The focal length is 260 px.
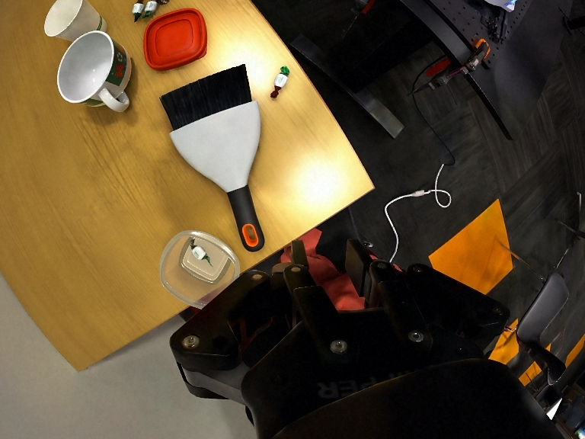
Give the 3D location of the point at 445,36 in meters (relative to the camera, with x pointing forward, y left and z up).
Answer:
(0.328, -0.266, 0.319)

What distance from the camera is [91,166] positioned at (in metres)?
0.381

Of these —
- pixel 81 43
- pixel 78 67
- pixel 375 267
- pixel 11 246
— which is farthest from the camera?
pixel 11 246

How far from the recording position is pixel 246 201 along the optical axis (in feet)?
1.314

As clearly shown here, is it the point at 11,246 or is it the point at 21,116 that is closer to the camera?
the point at 21,116

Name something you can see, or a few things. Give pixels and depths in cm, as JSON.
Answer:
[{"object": "white mug", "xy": [96, 83], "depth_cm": 33.9}, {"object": "chair", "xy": [530, 321], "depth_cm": 99.2}, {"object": "red lid", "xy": [166, 35], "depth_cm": 33.8}, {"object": "candy", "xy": [279, 84], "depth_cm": 37.4}]

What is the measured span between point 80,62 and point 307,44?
89.2 centimetres

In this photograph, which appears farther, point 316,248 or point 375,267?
point 316,248

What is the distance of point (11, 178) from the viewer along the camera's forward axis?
35.5cm

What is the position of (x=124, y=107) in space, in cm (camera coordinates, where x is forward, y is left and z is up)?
(32.6, 26.0, 17.4)

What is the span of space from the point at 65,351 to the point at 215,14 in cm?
87.3

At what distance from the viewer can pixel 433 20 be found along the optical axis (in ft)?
1.050

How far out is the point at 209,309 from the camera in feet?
0.305

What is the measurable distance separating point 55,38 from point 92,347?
0.722m

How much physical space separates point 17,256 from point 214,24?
0.695m

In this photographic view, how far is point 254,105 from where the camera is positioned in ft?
1.207

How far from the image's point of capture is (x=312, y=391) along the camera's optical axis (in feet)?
0.202

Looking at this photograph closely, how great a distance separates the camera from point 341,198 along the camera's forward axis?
440 mm
